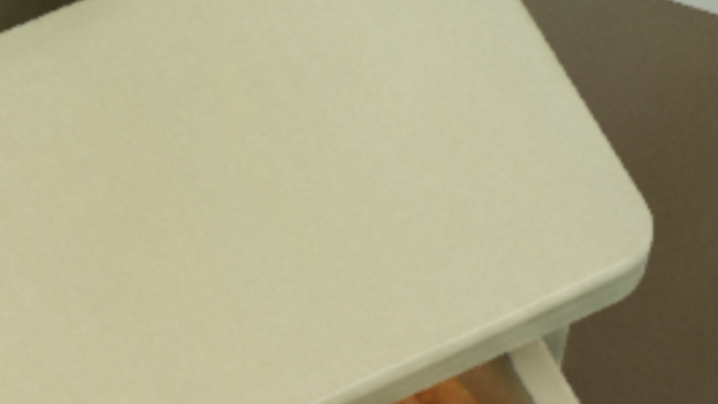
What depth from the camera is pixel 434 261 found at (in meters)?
0.37

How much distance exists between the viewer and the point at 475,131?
381mm

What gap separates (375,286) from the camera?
0.37 m

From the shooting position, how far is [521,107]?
0.38 m

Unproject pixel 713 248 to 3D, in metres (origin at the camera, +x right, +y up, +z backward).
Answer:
(0.060, -0.008, -0.499)

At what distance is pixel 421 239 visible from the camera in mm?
373

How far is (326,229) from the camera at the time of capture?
374 millimetres

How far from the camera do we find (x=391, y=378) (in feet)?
1.20

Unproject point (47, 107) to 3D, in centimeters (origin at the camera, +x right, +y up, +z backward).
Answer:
(-4.0, 1.2, -38.1)

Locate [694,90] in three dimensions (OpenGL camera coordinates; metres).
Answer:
(0.058, 0.019, -0.513)

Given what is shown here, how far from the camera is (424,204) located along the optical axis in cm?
37.6

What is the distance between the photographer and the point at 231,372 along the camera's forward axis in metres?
0.36
